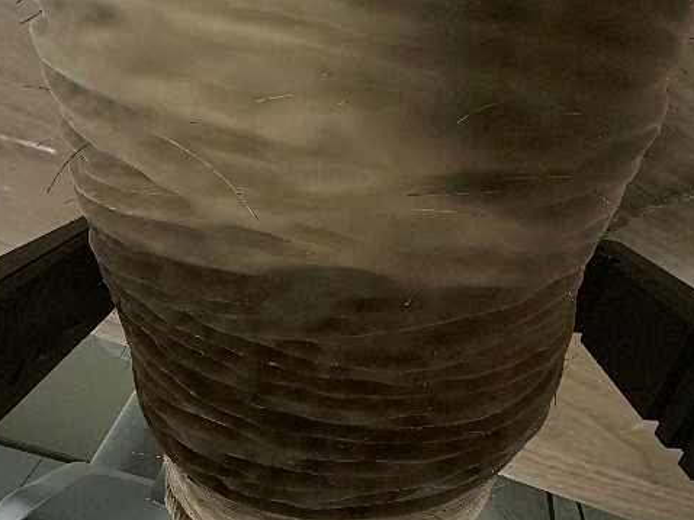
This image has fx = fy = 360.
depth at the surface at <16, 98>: 8.4 cm
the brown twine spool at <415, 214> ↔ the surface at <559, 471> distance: 18.8 cm
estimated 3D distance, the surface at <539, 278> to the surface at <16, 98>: 11.6 cm
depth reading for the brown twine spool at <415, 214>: 2.3 cm
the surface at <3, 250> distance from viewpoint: 10.9 cm
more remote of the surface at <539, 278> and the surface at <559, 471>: the surface at <559, 471>
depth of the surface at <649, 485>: 16.6 cm
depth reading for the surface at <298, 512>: 4.4 cm
